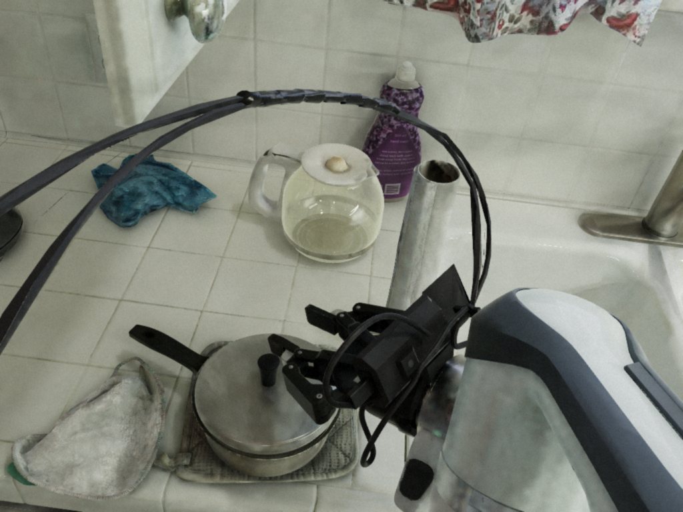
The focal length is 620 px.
How far is pixel (502, 425) from me, looking through this camera (cm)?
34.1 cm

does the tube near (440, 184) exceed 150 cm in distance from the camera
Reply YES or NO.
NO

What's the depth of the glass coffee carafe near (347, 185) in this frame (cm)?
84.8 cm

From this vantage point, how far off is the grey cloth near (91, 436) (cm)?
66.0 cm

Would you say pixel (453, 313) is behind pixel (667, 171), depth-wise, from the camera's view? Reply YES or NO.
NO

By what amount is pixel (262, 197) deeper than pixel (371, 103) (cm)?
57.5 cm

